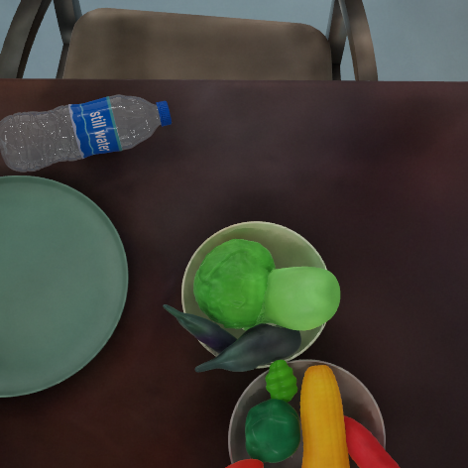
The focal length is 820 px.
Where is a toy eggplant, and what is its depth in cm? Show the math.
Location: (264, 338)
Endpoints: (241, 335), (253, 368)
Size in pixels = √((253 − 241)² + (368 − 335)²) = 35 px
Physical size ≈ 3.8 cm
Depth = focal length × physical size ÷ size in pixels = 820 × 3.8 ÷ 35 = 89.0 cm
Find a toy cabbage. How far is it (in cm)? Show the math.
Location: (226, 288)
Endpoints: (221, 324), (243, 239)
Size in pixels = √((243 − 221)² + (324 − 239)²) = 88 px
Physical size ≈ 9.8 cm
Depth = focal length × physical size ÷ size in pixels = 820 × 9.8 ÷ 88 = 91.3 cm
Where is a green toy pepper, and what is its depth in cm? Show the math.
Location: (275, 415)
Endpoints: (272, 398), (272, 463)
Size in pixels = 463 − 398 = 65 px
Physical size ≈ 6.8 cm
Depth = focal length × physical size ÷ size in pixels = 820 × 6.8 ÷ 65 = 85.8 cm
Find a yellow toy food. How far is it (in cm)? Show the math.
Location: (320, 385)
Endpoints: (301, 420), (343, 420)
Size in pixels = 343 − 301 = 42 px
Physical size ≈ 4.6 cm
Depth = focal length × physical size ÷ size in pixels = 820 × 4.6 ÷ 42 = 89.8 cm
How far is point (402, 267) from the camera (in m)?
1.025
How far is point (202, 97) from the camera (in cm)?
106.6
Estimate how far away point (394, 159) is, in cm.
107.0
